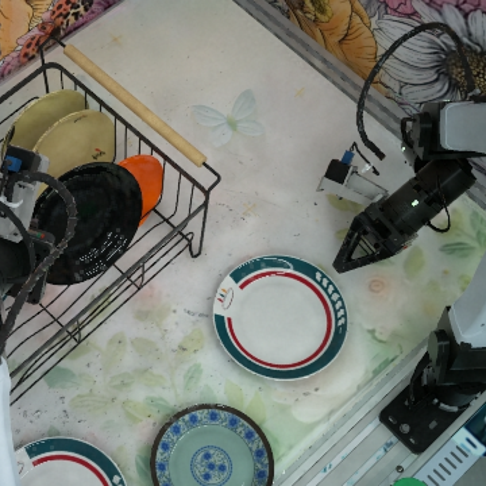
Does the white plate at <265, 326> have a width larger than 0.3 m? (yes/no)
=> No.
